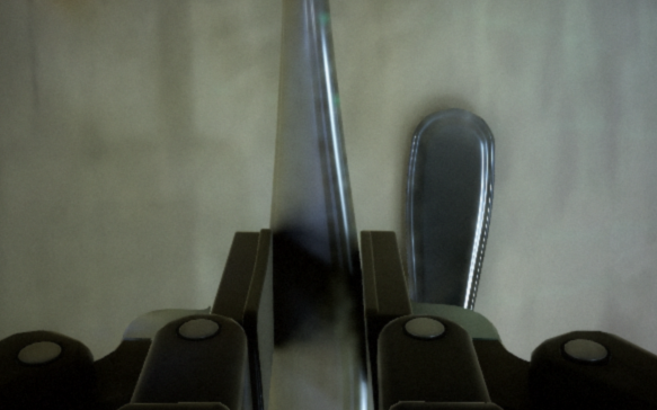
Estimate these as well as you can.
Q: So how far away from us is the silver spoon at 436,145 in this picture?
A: Approximately 19.6 cm.
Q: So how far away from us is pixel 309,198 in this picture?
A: Approximately 13.5 cm.
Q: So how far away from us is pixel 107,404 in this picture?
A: Approximately 9.5 cm.
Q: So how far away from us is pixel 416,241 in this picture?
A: Approximately 19.8 cm.
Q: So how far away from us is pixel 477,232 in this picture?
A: Approximately 19.9 cm.
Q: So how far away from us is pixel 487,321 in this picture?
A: Approximately 11.4 cm.
